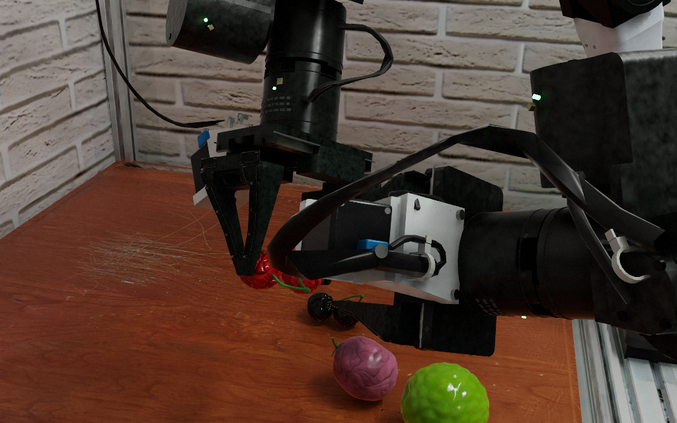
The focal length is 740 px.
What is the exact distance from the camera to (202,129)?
607mm

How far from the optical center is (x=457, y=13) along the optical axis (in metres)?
1.042

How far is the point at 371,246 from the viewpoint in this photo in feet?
1.098

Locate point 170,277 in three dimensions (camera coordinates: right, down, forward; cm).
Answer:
(-19.9, 7.9, 87.6)

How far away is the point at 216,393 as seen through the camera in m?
0.681

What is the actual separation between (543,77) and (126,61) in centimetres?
94.9

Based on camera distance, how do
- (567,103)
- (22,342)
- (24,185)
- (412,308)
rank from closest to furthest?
(567,103), (412,308), (22,342), (24,185)

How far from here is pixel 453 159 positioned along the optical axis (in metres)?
1.131

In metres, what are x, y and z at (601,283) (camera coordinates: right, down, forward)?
(0.111, 0.030, 0.313)

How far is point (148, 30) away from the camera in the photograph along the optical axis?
1.161 meters

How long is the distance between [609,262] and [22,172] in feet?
2.884

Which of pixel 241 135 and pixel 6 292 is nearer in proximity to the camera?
pixel 241 135

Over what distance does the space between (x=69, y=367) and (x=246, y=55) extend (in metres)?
0.376

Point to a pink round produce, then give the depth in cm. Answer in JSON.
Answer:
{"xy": [379, 373], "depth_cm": 64.8}

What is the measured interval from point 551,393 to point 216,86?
2.357ft

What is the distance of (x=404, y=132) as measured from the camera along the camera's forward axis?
1.130 metres

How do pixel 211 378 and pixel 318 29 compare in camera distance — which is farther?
pixel 211 378

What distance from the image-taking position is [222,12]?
0.493 meters
